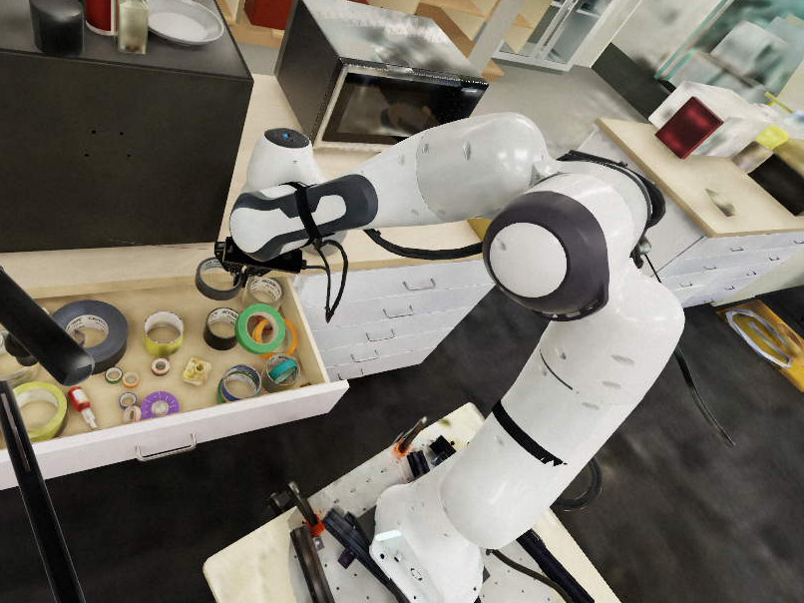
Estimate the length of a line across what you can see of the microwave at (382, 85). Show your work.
Actual size ≈ 64.1 cm
Edge pixels: (276, 62), (475, 105)
Apparent size = sqrt((475 - 276)^2 + (105 - 62)^2) = 204 px
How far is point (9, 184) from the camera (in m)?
0.800
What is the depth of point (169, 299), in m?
1.161
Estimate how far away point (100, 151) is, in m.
0.811
